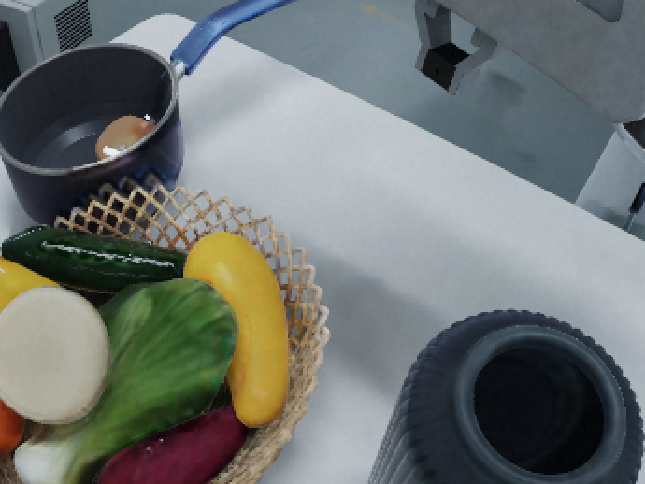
> What distance is the yellow elongated produce at (253,284) from the camera at?
Roughly 37.5 cm.
> What distance is the spot at (580,8) from the camera at?
Roughly 20.0 cm.
> What distance is the spot at (576,126) from the camera at?
Roughly 180.3 cm.
> What distance is the green leafy vegetable at (167,344) from the camera at?
Roughly 32.6 cm.
> What distance is the spot at (488,430) from the camera at?
Roughly 31.0 cm.
